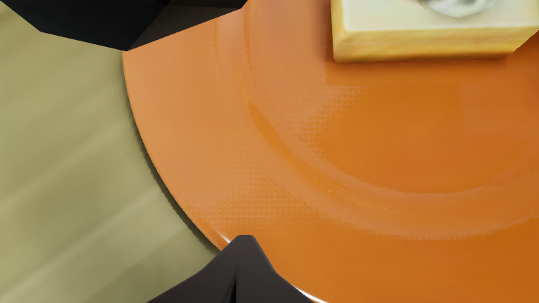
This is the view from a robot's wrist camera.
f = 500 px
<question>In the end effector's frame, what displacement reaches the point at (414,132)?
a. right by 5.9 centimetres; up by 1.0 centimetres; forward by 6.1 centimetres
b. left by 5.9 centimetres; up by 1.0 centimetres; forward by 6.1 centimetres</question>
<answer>a</answer>
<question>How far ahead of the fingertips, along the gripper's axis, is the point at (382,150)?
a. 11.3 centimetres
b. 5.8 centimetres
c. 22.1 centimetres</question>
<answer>b</answer>
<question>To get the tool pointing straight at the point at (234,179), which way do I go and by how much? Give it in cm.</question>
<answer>Left by 0.6 centimetres; up by 0.0 centimetres</answer>
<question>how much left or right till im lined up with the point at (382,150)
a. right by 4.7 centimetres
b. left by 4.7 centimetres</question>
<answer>a</answer>
